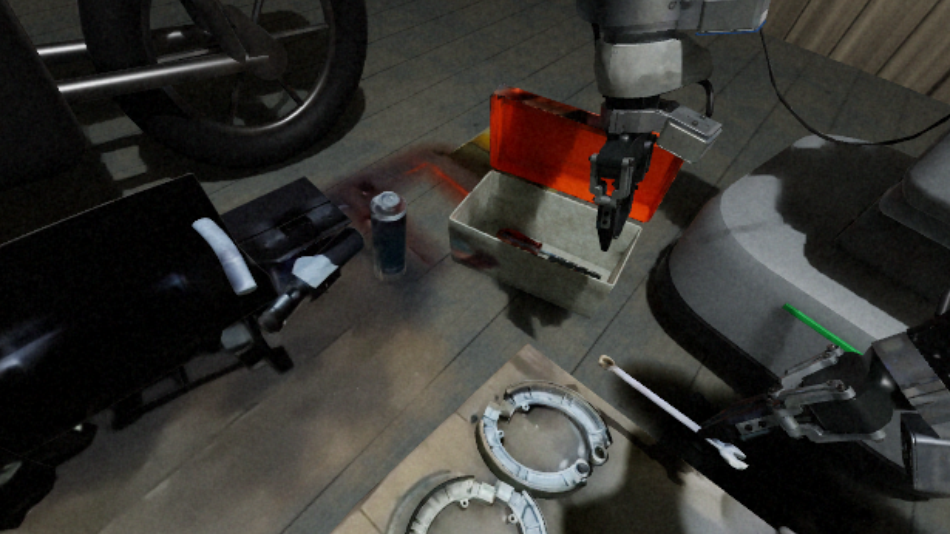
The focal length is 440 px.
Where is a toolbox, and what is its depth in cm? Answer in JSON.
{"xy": [558, 155], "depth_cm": 88.9}
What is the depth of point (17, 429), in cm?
57.9
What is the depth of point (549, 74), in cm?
158.7
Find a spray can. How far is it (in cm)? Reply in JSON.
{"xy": [383, 241], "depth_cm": 82.9}
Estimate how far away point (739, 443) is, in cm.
74.9
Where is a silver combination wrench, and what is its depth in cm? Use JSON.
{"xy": [606, 366], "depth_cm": 42.3}
